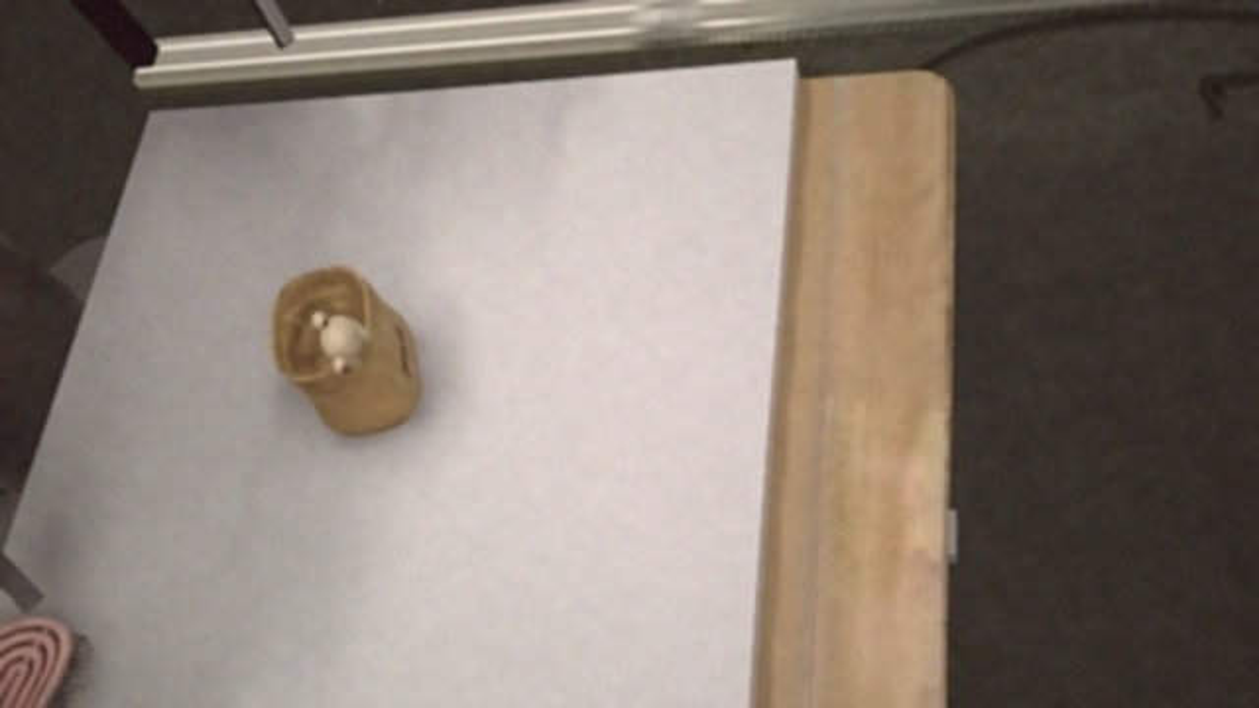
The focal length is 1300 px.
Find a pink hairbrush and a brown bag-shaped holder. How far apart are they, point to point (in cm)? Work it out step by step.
Pink hairbrush: at (34, 685), depth ≈ 74.9 cm
Brown bag-shaped holder: at (327, 339), depth ≈ 72.4 cm
Offset across the image ≈ 26.5 cm
Depth offset = 74.9 - 72.4 = 2.5 cm
Distance = √(offset across the image² + depth offset²) = √(26.5² + 2.5²) = 26.6 cm
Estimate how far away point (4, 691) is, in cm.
75.3
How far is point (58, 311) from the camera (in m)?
0.965
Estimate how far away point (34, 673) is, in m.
0.751
